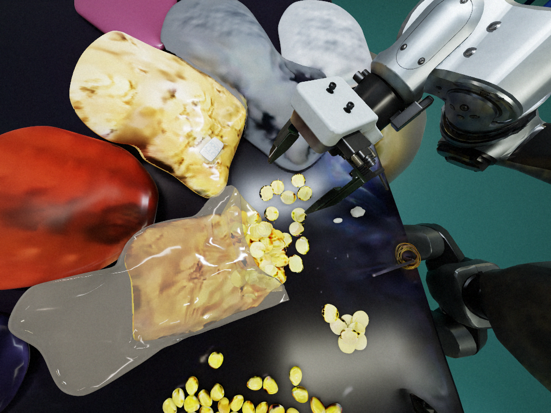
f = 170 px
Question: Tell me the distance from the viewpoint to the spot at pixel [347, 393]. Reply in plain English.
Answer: Measured from the camera, the spot at pixel [347, 393] is 33.4cm away.

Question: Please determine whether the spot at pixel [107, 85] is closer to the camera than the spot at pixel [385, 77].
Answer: no

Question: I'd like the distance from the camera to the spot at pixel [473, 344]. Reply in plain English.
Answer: The range from the camera to the spot at pixel [473, 344] is 40.0cm.

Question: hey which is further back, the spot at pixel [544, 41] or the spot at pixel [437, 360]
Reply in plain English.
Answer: Depth comparison of the spot at pixel [544, 41] and the spot at pixel [437, 360]: the farther is the spot at pixel [437, 360].

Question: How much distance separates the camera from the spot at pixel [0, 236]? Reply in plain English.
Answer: The distance from the camera to the spot at pixel [0, 236] is 33.2cm.

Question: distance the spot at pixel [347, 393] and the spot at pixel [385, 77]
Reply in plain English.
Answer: The spot at pixel [385, 77] lies at a distance from the spot at pixel [347, 393] of about 50.3cm.

